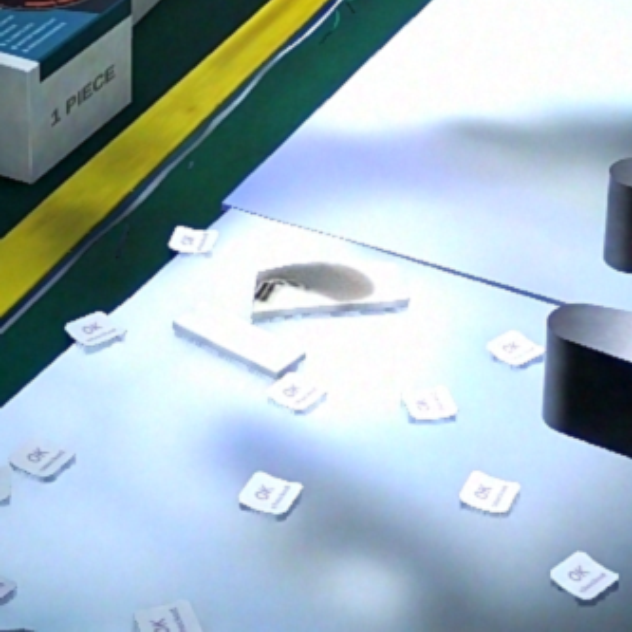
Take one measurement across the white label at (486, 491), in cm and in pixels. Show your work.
True size ≈ 2.1 cm
Endpoints: (464, 485), (514, 500)
Size in pixels = √((514 - 464)² + (500 - 485)²) = 52 px
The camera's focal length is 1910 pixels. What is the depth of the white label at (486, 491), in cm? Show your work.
Distance = focal length × true size / size in pixels = 1910 × 2.1 / 52 = 77.1 cm
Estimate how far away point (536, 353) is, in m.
0.841
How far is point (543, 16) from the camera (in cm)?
113.7
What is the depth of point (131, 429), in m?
0.772
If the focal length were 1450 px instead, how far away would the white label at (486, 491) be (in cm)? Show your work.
Distance = focal length × true size / size in pixels = 1450 × 2.1 / 52 = 58.6 cm
